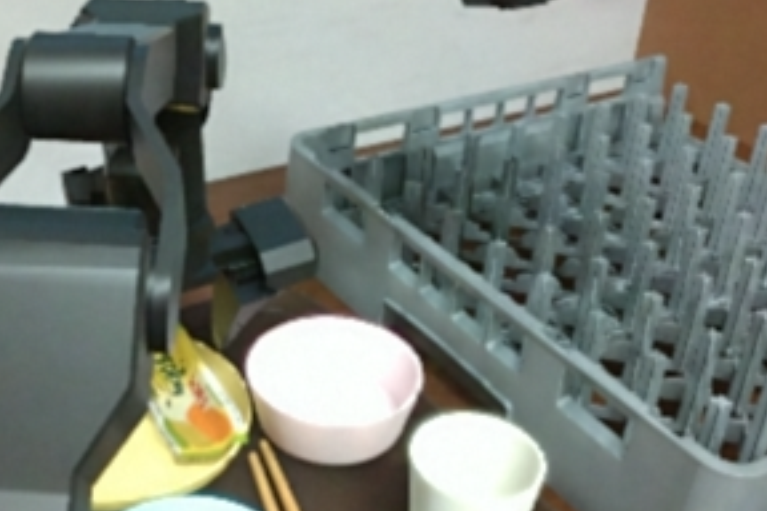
Width-wise, the pale pink bowl seen at (358, 373) comes in at 11.7cm.
From the white cup seen at (499, 475) to the pale pink bowl seen at (358, 373) it is 16.9cm.
When the pale pink bowl seen at (358, 373) and the white cup seen at (499, 475) are compared by camera distance, the farther is the pale pink bowl.
